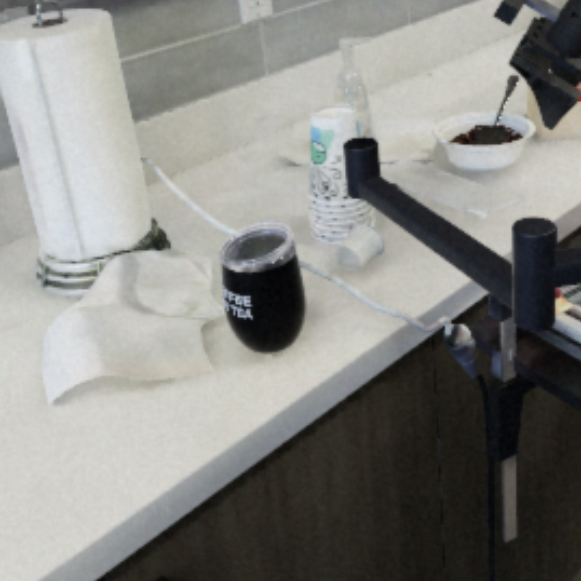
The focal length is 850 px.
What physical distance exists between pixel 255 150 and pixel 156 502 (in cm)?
82.2

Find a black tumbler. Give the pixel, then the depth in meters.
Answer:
(260, 327), 0.889 meters

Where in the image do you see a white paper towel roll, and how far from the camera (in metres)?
(61, 122), 0.979 metres

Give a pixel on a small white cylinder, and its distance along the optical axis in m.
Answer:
[361, 238], 1.047 m

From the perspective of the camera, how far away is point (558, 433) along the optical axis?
1.35 meters

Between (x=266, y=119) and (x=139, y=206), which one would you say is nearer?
(x=139, y=206)

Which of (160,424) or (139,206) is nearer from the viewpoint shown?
(160,424)

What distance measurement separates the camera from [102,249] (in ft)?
3.51

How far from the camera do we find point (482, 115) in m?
1.34

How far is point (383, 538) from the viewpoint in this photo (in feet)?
3.51

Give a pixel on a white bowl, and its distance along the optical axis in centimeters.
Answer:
[487, 160], 124.8 centimeters

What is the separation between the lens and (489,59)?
1800mm

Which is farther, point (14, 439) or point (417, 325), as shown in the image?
point (417, 325)

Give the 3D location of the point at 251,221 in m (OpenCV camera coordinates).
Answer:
(-0.055, -0.100, 1.219)

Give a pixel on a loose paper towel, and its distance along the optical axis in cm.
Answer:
(160,325), 98.0 cm

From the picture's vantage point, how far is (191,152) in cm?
141.8

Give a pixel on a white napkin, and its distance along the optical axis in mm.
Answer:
(463, 191), 1219 mm

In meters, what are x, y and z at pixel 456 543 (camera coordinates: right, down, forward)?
(0.230, 0.343, 1.210)

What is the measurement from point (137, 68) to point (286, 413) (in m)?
0.69

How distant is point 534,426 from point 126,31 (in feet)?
2.80

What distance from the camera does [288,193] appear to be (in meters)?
1.29

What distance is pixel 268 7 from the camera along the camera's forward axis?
1.43 m

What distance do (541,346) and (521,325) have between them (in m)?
0.47
